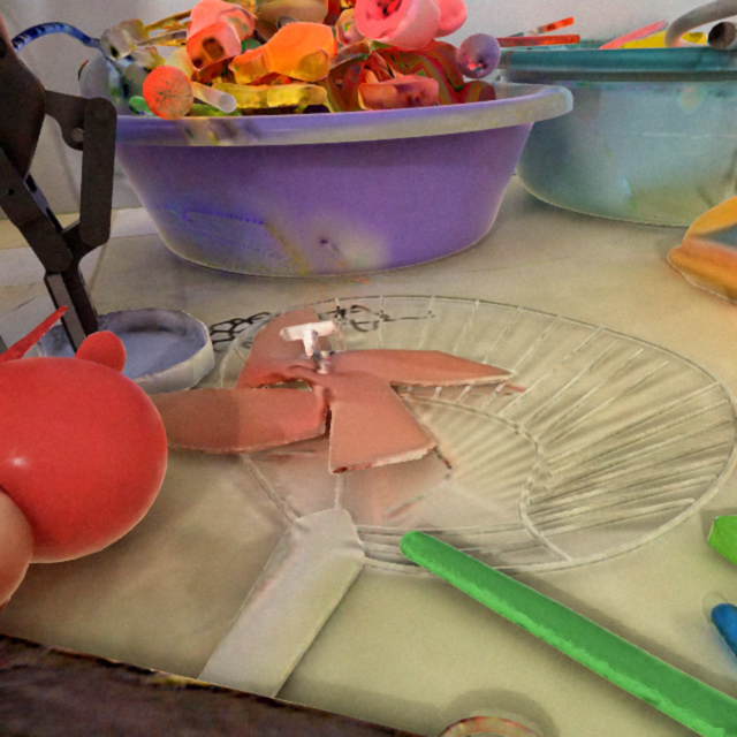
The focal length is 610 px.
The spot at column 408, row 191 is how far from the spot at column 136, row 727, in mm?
~304 mm

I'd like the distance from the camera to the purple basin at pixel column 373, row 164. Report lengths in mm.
~341 mm

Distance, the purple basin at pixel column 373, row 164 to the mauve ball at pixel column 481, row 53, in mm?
~94 mm

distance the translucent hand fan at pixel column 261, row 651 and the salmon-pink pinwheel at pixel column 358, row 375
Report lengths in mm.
~126 mm

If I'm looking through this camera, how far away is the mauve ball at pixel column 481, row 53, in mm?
~353 mm

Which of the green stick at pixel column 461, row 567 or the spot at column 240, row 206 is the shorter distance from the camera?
the green stick at pixel column 461, row 567

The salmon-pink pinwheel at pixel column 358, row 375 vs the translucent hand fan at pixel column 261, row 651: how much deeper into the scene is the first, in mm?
~106 mm

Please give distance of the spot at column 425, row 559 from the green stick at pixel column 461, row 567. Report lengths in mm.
~10 mm

